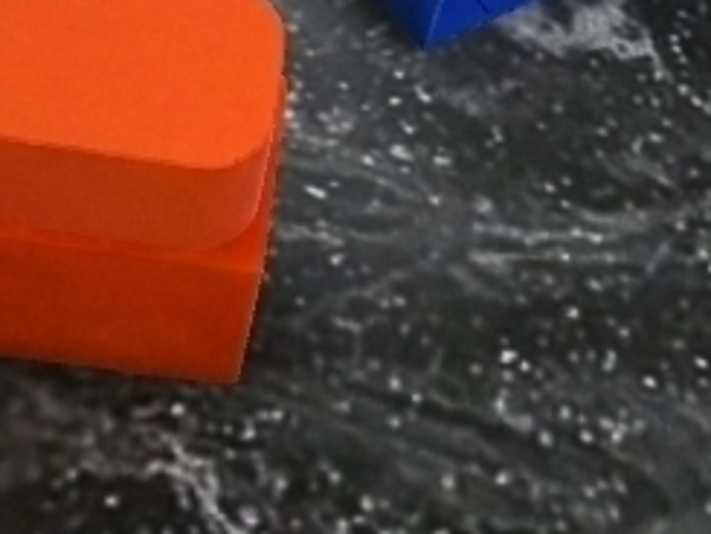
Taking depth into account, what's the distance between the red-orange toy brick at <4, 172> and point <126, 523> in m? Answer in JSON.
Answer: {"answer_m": 0.060}
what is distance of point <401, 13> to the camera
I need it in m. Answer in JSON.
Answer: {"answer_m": 0.255}
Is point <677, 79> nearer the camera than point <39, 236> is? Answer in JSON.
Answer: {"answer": false}
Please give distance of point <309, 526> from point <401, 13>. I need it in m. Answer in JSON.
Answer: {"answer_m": 0.093}
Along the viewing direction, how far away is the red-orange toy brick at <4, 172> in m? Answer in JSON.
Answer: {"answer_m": 0.176}
